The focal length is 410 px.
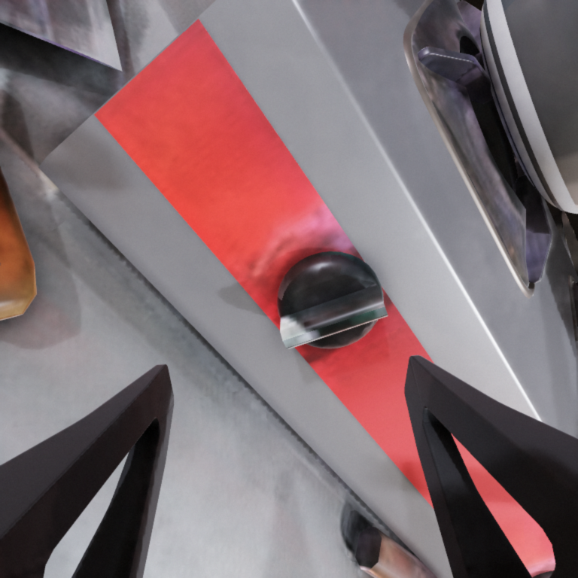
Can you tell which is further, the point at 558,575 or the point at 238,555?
the point at 238,555

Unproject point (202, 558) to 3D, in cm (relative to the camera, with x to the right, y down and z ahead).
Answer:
(-4.2, 13.1, 20.0)

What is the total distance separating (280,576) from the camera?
231 millimetres

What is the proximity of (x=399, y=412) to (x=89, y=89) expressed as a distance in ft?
0.790

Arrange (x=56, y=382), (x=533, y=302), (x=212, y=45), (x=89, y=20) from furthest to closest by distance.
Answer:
(x=533, y=302), (x=89, y=20), (x=56, y=382), (x=212, y=45)

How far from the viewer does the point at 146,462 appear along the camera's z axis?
100 millimetres

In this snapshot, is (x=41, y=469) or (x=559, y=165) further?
(x=559, y=165)

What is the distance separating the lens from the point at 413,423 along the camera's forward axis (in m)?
0.113

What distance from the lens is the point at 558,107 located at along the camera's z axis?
0.210 m

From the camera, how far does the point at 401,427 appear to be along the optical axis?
9.15 inches

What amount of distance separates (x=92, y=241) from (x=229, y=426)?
12.1 centimetres

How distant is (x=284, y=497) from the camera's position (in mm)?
247

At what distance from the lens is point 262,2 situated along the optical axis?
0.141 m

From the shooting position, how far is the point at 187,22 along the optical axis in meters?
0.288

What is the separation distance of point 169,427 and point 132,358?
0.096 metres

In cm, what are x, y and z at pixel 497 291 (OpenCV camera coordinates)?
(11.6, 0.1, 23.0)

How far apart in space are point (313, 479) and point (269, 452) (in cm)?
4.3
